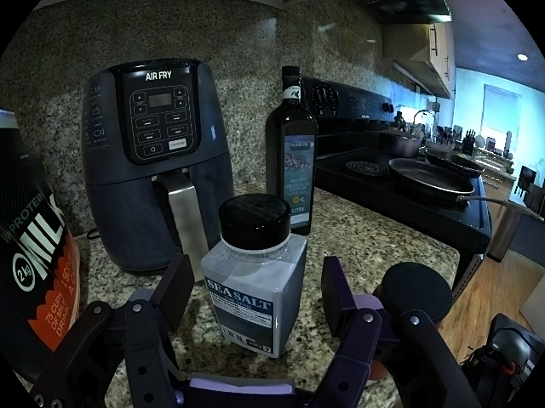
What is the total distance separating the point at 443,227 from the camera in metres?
0.36

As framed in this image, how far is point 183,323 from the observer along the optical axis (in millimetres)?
228

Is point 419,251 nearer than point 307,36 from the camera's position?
Yes

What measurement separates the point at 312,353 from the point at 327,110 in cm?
66.6

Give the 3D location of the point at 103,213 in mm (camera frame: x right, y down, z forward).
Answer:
(-226, 13, 222)

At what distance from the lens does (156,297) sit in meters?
0.07

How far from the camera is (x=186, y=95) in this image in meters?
0.23

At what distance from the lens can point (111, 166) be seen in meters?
0.20

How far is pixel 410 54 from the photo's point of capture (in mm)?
782

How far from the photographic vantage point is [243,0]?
1.339 feet

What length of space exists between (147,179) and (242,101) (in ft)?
1.39

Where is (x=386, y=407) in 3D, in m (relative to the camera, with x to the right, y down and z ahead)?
(0.117, 0.210, 0.123)

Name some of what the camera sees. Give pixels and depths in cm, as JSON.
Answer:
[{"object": "pot", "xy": [388, 147], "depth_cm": 83.8}, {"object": "frying pan", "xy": [458, 162], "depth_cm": 77.8}, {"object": "container", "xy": [242, 264], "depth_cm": 15.1}, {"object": "dark oil bottle", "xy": [284, 123], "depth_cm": 30.0}, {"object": "air fryer", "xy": [162, 131], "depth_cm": 22.1}]

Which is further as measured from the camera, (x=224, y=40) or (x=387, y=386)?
(x=224, y=40)

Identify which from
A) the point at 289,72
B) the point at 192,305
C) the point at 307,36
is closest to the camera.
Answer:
the point at 192,305

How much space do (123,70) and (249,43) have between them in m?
0.45

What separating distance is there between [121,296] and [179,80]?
0.32m

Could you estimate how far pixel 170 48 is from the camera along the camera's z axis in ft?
1.22
